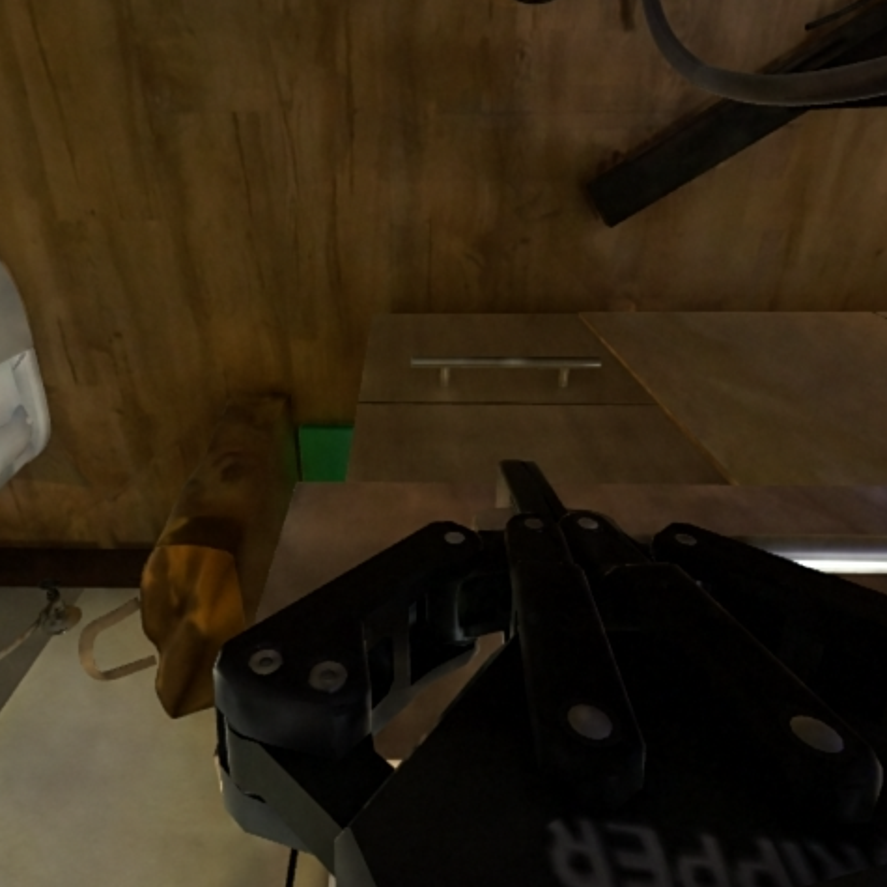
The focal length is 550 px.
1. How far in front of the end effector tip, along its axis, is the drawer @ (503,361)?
Something like 410 millimeters.
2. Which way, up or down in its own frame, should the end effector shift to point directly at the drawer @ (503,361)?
Shift down.
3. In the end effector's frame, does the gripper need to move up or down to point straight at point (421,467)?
It's down.
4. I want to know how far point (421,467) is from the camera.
Close to 452 millimeters.
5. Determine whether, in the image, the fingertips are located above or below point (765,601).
The fingertips appear above point (765,601) in the image.
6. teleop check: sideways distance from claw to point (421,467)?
It's 18 millimeters to the left.
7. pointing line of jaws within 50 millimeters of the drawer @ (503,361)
no
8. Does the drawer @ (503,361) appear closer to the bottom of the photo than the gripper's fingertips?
No.
